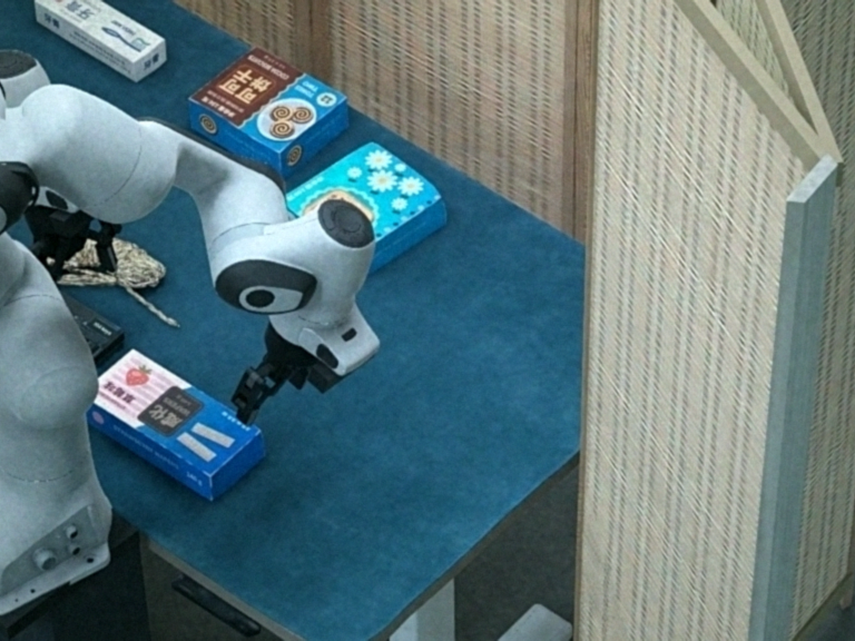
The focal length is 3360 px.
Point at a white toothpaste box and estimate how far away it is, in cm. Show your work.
Position in the image: (118, 43)
Edge pixels: (86, 52), (113, 8)
Size in pixels = sqrt((113 - 86)^2 + (52 - 8)^2) = 52 px
True size: about 7.0 cm
Depth = focal length * true size / size in pixels = 3360 * 7.0 / 52 = 452.3 cm
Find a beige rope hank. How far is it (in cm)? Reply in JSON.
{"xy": [145, 275], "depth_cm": 425.0}
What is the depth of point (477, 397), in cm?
415.2
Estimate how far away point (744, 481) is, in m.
3.525
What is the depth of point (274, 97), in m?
4.435
